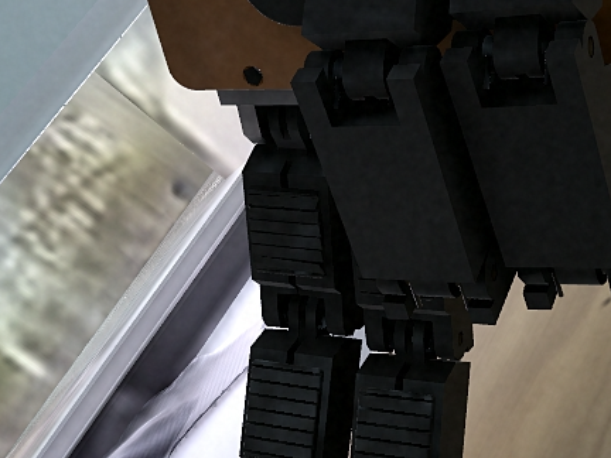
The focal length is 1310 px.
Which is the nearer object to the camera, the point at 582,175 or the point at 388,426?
the point at 582,175

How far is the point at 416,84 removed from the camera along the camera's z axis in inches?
9.19

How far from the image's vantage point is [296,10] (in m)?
0.292

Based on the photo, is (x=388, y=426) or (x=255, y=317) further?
(x=255, y=317)

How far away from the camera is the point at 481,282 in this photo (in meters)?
0.268

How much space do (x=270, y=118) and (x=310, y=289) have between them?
0.157ft

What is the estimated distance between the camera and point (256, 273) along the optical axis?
0.354 meters

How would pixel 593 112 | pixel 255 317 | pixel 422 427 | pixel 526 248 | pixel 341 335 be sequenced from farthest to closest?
pixel 255 317
pixel 341 335
pixel 422 427
pixel 526 248
pixel 593 112

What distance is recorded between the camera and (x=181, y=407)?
105.8 centimetres

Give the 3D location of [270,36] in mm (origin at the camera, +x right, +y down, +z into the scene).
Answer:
(-8, -45, 303)

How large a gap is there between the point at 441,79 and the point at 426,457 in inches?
4.87

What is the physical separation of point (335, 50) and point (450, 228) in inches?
1.62

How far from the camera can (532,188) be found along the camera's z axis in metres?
0.248

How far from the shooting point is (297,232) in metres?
0.341

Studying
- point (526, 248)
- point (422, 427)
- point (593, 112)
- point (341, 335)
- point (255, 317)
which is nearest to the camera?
point (593, 112)

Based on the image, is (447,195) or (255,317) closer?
(447,195)

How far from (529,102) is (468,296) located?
2.06 inches

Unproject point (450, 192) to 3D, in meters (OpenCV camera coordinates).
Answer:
(0.028, -0.007, 0.249)

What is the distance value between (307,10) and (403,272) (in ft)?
0.191

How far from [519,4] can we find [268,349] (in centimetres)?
15.2

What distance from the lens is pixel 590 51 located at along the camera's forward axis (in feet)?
0.763

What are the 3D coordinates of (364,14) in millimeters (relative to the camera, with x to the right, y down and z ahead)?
(11, -39, 239)

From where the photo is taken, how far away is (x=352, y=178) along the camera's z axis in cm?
25.5
